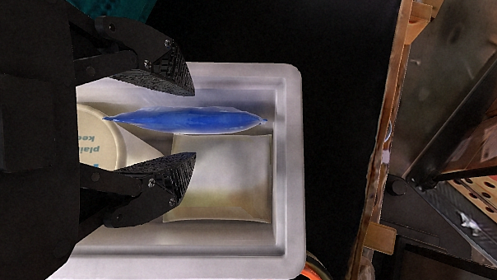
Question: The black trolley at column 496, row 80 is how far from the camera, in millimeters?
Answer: 1129 mm

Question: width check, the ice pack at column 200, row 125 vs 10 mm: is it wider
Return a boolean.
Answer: True

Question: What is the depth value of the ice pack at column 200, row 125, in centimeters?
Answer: 18 cm

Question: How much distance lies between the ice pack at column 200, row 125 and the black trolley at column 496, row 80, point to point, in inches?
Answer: 57 in

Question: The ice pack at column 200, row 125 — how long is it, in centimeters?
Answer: 11 cm

